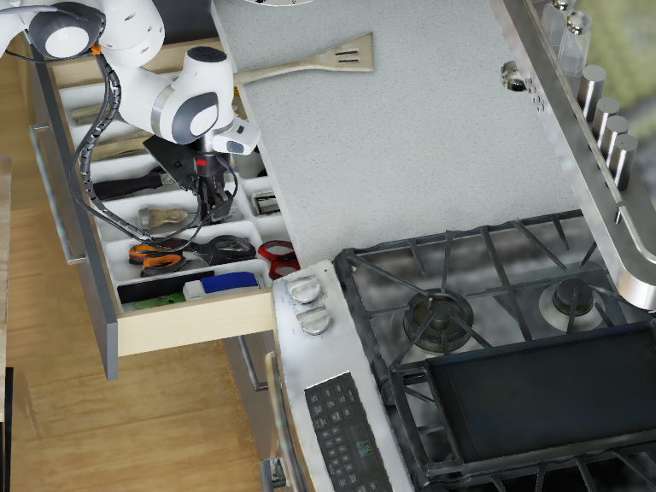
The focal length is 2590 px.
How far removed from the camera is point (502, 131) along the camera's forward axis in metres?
4.624

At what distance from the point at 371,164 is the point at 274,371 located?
16.62 inches

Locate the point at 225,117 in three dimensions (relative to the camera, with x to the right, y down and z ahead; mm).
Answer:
(-176, -222, 4455)

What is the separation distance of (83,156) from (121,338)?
37.7 centimetres

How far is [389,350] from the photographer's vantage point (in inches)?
169.88

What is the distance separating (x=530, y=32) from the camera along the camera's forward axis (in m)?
3.634

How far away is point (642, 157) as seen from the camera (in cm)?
347.1

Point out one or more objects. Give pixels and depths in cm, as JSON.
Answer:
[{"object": "open drawer", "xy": [179, 316], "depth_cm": 441.0}, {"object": "glass shaker", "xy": [579, 30], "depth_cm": 351.9}, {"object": "black griddle", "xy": [532, 380], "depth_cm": 417.6}]

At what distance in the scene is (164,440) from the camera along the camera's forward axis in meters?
5.238

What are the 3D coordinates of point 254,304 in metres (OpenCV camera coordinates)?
(-0.125, 0.101, 4.442)

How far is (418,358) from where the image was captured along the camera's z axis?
14.137 feet

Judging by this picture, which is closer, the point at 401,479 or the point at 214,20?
the point at 401,479

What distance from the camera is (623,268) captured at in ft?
11.046

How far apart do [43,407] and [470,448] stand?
1.434 m

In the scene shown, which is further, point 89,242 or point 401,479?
point 89,242

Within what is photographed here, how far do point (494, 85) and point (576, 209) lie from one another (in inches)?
12.57

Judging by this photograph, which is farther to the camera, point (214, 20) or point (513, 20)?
point (214, 20)

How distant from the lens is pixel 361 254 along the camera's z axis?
441.2 centimetres
